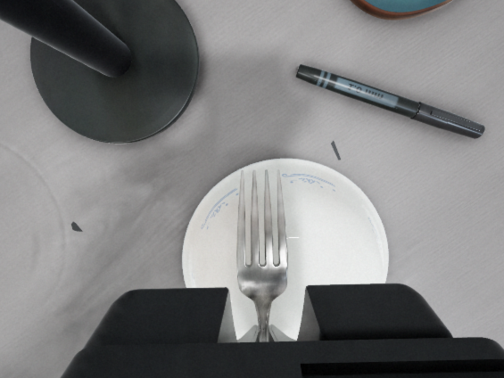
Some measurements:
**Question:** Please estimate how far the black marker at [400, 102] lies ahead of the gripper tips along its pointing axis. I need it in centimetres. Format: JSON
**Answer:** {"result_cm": 8.1}

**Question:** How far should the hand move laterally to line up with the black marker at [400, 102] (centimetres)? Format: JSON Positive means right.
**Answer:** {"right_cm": 9.6}

